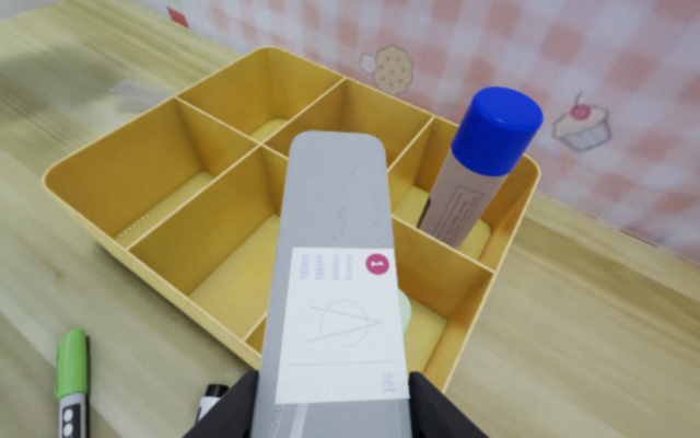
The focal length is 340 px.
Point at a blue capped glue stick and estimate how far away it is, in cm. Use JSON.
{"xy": [462, 194], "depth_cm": 20.6}
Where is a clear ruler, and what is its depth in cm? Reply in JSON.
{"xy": [141, 90], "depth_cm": 39.0}
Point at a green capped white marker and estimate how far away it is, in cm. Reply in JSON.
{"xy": [76, 407], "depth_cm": 19.7}
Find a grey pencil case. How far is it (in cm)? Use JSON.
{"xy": [334, 196], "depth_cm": 13.5}
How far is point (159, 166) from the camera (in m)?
0.279
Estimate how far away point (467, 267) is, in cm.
19.8
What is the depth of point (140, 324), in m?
0.239
